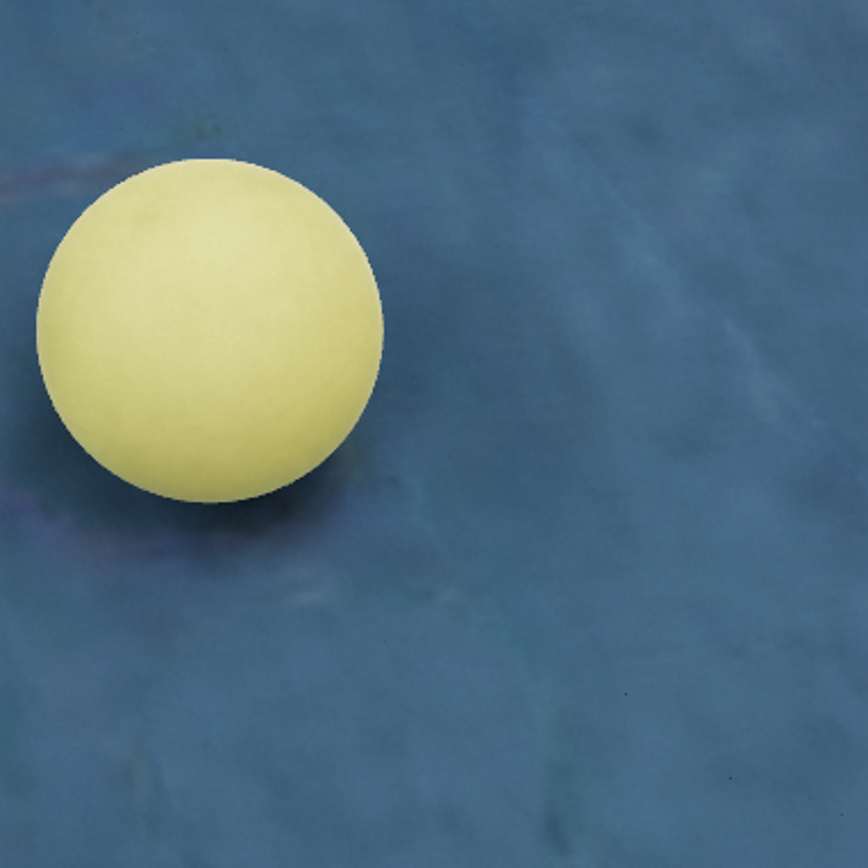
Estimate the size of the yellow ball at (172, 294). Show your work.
Real size ≈ 6.1 cm
Edge pixels: (87, 209), (331, 453)
Apparent size = sqrt((331 - 87)^2 + (453 - 209)^2) = 345 px
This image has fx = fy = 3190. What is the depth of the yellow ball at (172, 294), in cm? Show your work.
Distance = focal length * real size / apparent size = 3190 * 6.1 / 345 = 56.4 cm
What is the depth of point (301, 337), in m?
0.558
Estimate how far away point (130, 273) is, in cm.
55.5
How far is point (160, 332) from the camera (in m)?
0.552
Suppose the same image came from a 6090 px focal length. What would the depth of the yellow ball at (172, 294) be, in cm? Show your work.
Distance = focal length * real size / apparent size = 6090 * 6.1 / 345 = 107.7 cm
